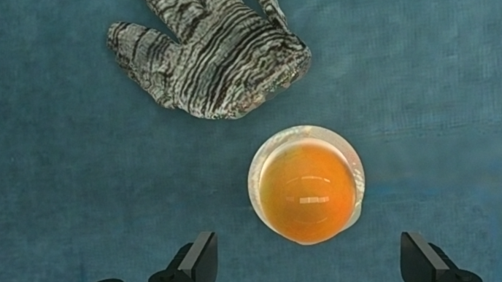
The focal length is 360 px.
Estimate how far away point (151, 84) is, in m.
0.267
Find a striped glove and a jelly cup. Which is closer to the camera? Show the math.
Striped glove: pixel (225, 51), depth: about 25.2 cm
Jelly cup: pixel (303, 177), depth: about 22.8 cm
Depths: 22.8 < 25.2
Answer: jelly cup
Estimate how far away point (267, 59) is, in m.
0.243
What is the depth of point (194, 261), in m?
0.136
